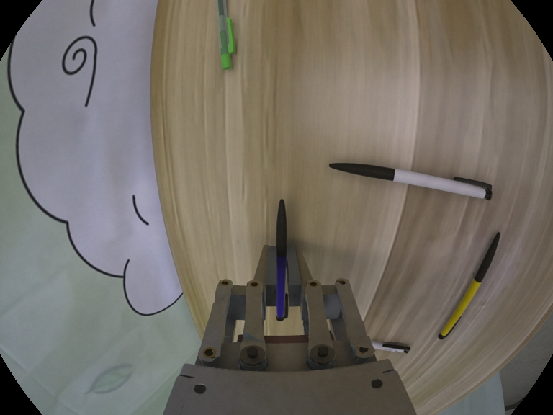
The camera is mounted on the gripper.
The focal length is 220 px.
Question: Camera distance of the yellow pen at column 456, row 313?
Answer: 15.0 centimetres

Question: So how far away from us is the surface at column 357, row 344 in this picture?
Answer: 7.6 centimetres

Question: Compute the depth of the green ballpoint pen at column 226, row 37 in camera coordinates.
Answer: 15.4 centimetres

